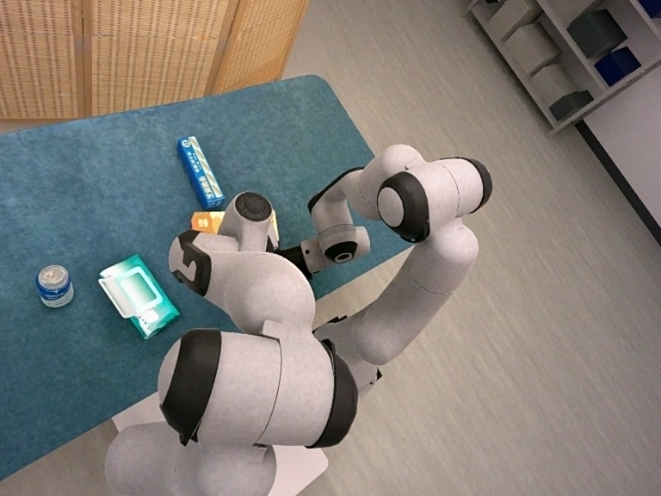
Between the blue biscuit box near <206, 185> and the spot at <495, 368>, what's closest to the camera?
Answer:
the blue biscuit box near <206, 185>
Between the spot at <198, 225> and the spot at <238, 386>, what's closest to the camera?
Answer:
the spot at <238, 386>
Between the spot at <54, 451> and the spot at <525, 486>, what's closest to the camera?
Answer:
the spot at <54, 451>
Depth of the spot at <475, 446> from the viewer in centimetres?
Answer:
roughly 225 centimetres
Please give distance of the spot at <495, 368> from the blue biscuit box near <206, 185>. [centimetres]
Answer:
roughly 193 centimetres
Looking at this photo, what's the depth of the spot at <493, 466> in centimetres?
Answer:
roughly 225 centimetres
